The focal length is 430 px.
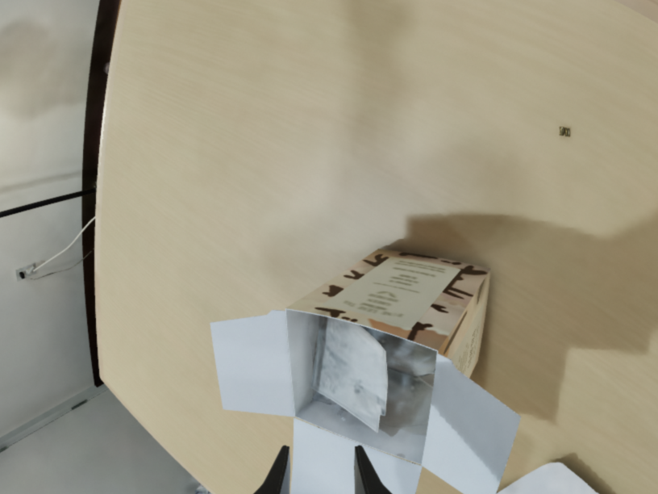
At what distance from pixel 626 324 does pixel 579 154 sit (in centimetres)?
10.7

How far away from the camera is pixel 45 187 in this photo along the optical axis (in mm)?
1642

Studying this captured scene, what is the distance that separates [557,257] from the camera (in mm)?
232

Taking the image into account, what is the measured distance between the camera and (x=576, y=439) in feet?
0.819

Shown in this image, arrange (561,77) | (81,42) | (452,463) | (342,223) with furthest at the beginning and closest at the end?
(81,42) > (342,223) > (561,77) > (452,463)

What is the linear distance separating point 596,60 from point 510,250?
0.125 metres

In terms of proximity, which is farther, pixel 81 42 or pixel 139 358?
pixel 81 42

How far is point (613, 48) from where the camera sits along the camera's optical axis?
0.181 metres

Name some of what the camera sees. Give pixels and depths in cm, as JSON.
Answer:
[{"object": "open box", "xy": [246, 364], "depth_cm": 22.6}]

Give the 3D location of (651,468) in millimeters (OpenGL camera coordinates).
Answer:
(235, -157, -220)

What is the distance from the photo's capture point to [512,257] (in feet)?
0.813

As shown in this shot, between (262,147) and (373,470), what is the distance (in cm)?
25.3

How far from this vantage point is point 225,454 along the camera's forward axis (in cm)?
49.8

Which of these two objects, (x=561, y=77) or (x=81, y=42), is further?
(x=81, y=42)

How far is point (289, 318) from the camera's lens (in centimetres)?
21.5

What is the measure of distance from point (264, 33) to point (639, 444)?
0.405 metres

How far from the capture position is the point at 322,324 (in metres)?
0.234

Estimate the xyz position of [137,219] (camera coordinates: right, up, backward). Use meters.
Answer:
(-0.214, 0.032, -0.448)
